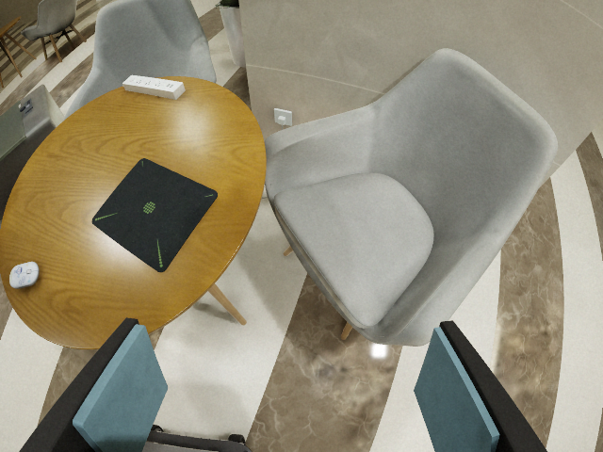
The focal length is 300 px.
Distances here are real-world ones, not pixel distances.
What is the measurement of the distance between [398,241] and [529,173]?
1.445ft

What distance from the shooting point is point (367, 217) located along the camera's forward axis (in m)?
0.904

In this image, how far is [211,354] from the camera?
1136 millimetres

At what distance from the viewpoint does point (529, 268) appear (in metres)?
1.310

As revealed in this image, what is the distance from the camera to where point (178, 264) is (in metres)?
0.531

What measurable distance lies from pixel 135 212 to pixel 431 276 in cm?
78.4

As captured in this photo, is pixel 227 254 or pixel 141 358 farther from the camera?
pixel 227 254

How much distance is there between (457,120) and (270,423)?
1.268m

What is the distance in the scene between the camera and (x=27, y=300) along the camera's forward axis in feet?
1.556

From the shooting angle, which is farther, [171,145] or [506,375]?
[506,375]

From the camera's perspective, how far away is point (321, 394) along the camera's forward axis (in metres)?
1.069

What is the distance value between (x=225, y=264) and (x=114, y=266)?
0.241 meters

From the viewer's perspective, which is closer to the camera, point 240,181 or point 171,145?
point 240,181

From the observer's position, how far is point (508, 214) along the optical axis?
2.265 ft

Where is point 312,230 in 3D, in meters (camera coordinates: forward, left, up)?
(0.860, -0.031, -0.012)

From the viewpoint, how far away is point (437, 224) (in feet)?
3.042

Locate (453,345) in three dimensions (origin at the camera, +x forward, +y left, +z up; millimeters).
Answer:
(68, -40, -31)
